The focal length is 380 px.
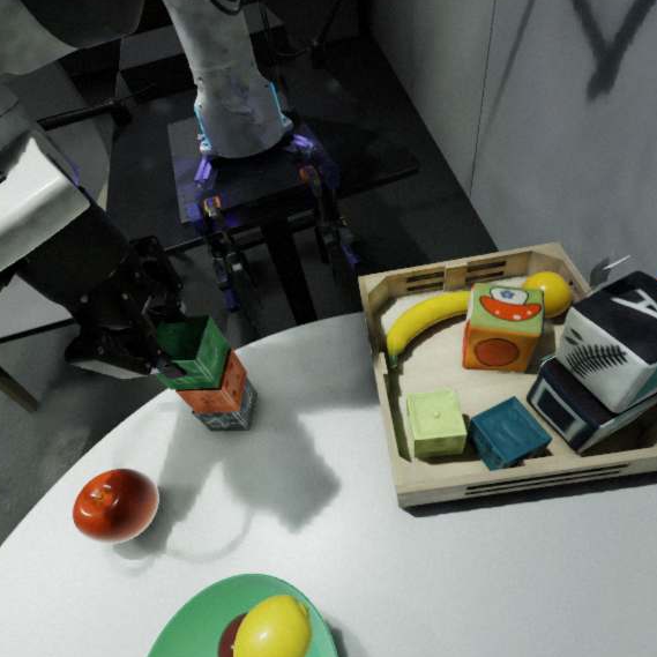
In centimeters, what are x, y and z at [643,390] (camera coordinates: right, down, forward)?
(26.2, 5.2, 30.7)

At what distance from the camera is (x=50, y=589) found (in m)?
0.411

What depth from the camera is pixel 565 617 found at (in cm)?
32.0

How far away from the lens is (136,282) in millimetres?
330

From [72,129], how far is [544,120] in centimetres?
162.6

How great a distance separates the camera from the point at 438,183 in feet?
6.724

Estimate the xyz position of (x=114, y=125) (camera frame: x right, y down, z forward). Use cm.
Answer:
(-57.9, -55.1, 107.4)

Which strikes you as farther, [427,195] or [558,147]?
[427,195]

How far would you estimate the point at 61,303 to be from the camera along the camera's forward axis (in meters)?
0.286

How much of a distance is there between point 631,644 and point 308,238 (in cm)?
182.1

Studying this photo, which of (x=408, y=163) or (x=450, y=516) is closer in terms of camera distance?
(x=450, y=516)

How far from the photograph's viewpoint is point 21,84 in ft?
4.342

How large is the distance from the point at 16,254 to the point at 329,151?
0.693 m

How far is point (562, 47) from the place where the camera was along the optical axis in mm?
997

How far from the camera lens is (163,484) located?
18.20 inches

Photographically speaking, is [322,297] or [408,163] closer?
[408,163]

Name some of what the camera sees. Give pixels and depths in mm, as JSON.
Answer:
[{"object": "grey block", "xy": [241, 420], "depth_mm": 462}, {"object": "green block", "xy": [201, 352], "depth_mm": 373}, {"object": "red fruit", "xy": [107, 506], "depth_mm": 381}, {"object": "yellow lemon", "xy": [271, 652], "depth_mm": 270}, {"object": "blue block", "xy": [509, 435], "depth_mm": 369}]

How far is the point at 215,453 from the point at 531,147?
1326 mm
